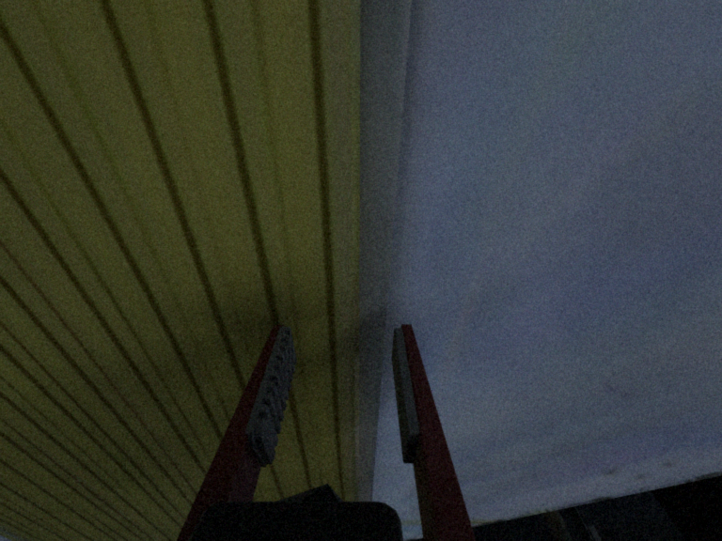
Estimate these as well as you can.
### Sighting down the gripper, is point (x=230, y=292) within 20 millimetres of that line? Write 1 for yes and 0 for no.
0

### Which is the shorter reach from the fingertips, point (x=72, y=236) or point (x=151, y=214)?
Point (x=151, y=214) is the nearer one.

### Checking: how far is point (x=230, y=292) from my camera right now? Give it in mm.
Somewhere near 120 millimetres.

